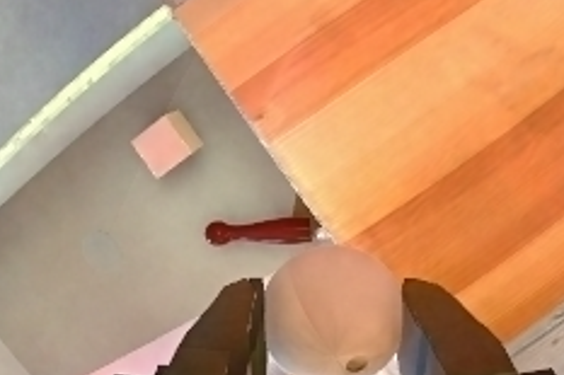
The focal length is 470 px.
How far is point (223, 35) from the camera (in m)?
0.208
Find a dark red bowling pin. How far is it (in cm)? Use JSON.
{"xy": [262, 231], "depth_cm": 29.9}
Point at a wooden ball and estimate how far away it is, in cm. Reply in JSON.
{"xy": [347, 291], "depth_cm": 10.9}
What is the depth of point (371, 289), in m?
0.111
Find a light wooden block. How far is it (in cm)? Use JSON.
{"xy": [168, 136], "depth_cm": 27.5}
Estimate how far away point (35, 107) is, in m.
0.751
